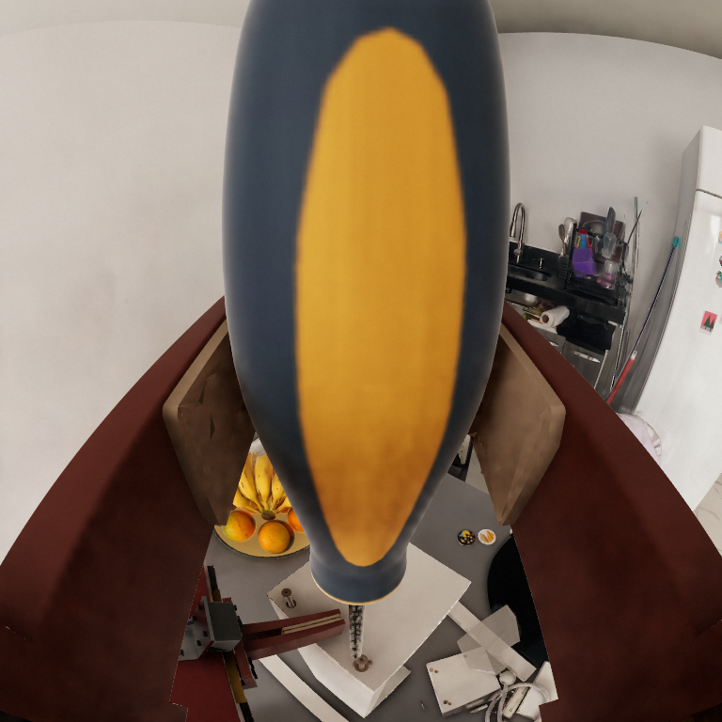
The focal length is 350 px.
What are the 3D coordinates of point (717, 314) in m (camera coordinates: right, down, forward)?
(1.495, -0.195, 0.936)

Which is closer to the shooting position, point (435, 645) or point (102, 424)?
point (102, 424)

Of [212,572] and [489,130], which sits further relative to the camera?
[212,572]

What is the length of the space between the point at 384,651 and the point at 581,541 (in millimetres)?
234

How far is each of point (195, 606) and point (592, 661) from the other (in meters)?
0.23

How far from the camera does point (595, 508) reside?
2.7 centimetres

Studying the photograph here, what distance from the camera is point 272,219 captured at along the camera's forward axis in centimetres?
2.9

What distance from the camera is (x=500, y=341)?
49 millimetres

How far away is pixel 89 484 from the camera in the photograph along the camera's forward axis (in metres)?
0.02

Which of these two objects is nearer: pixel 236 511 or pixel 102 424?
pixel 102 424

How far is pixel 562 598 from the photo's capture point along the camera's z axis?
2.9 cm

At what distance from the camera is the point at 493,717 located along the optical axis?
333mm

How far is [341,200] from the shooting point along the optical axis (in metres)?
0.03

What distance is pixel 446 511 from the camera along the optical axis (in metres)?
0.74

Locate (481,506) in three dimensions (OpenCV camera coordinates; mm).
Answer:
(283, 340, 751)

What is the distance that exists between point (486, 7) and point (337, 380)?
0.04 meters
